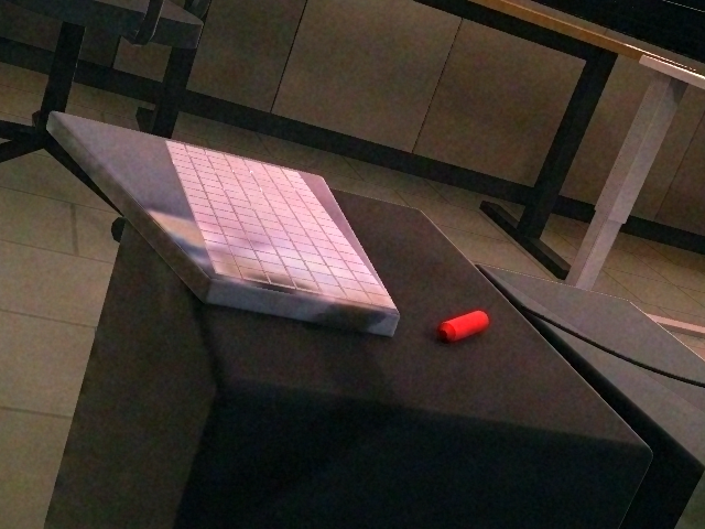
<question>What is the depth value of the surface at column 65, row 141?
A) 46 centimeters
B) 24 centimeters
C) 162 centimeters
D) 86 centimeters</question>
<answer>D) 86 centimeters</answer>
<question>Which is farther from the spot the photo was taken from, the red cylinder @ column 472, row 327 or the surface at column 54, row 331?
A) the red cylinder @ column 472, row 327
B) the surface at column 54, row 331</question>
<answer>B) the surface at column 54, row 331</answer>
<question>The surface at column 148, row 274 and the surface at column 412, row 389: which of them is farther from the lens?
A) the surface at column 148, row 274
B) the surface at column 412, row 389</question>
<answer>A) the surface at column 148, row 274</answer>
<question>How far from the camera would you say the surface at column 120, row 273 is?
A) 46 centimeters
B) 202 centimeters
C) 96 centimeters
D) 22 centimeters</question>
<answer>C) 96 centimeters</answer>
<question>In terms of distance to the camera, which is greater: the surface at column 284, row 223 or the surface at column 613, row 510?
A) the surface at column 613, row 510
B) the surface at column 284, row 223</question>
<answer>B) the surface at column 284, row 223</answer>
